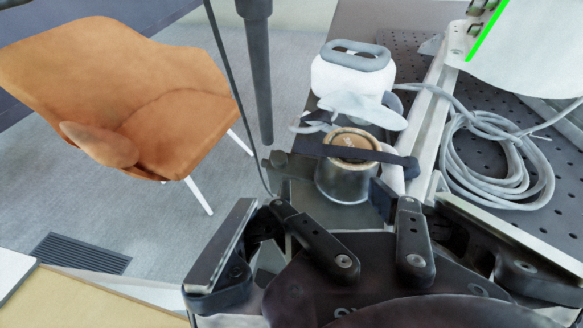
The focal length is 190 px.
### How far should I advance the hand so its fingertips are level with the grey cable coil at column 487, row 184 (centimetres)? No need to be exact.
About 3cm, forward only.

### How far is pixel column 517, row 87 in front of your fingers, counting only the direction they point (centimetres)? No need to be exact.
About 9cm, forward only.

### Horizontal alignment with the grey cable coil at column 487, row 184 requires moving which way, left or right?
Easy: right.

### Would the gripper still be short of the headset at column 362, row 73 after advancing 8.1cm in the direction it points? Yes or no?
yes

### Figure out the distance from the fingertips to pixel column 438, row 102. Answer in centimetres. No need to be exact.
It's 21cm.

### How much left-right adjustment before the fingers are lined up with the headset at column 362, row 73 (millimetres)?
Roughly 68mm right for the headset at column 362, row 73.

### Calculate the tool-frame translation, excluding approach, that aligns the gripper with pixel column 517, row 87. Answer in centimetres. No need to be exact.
Move the gripper 24cm right and 9cm up.

